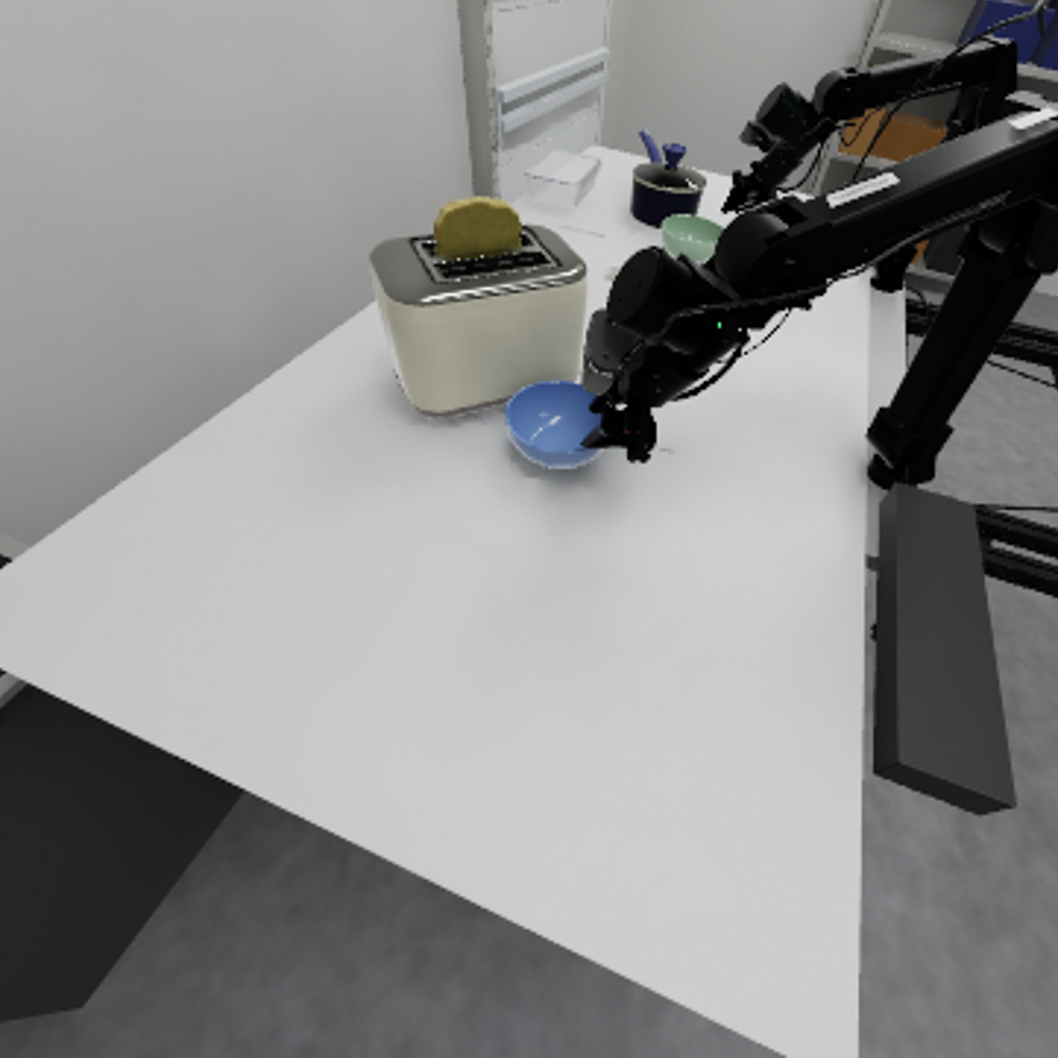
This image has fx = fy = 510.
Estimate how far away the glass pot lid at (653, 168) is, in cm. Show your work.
Real size ≈ 13.1 cm
Endpoints: (633, 168), (690, 168)
Size in the image = 690 − 633 = 57 px
Distance from the camera = focal length × real size / size in the image = 510 × 13.1 / 57 = 117.2 cm
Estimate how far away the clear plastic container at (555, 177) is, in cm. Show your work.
Real size ≈ 17.1 cm
Endpoints: (525, 169), (594, 187)
Size in the image = √((594 − 525)² + (187 − 169)²) = 71 px
Distance from the camera = focal length × real size / size in the image = 510 × 17.1 / 71 = 122.8 cm
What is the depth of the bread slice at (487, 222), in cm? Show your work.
Real size ≈ 9.9 cm
Endpoints: (433, 229), (518, 219)
Size in the image = √((518 − 433)² + (229 − 219)²) = 86 px
Distance from the camera = focal length × real size / size in the image = 510 × 9.9 / 86 = 58.7 cm
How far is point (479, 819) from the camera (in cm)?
39.3
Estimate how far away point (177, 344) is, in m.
1.026
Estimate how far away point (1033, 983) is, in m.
0.943
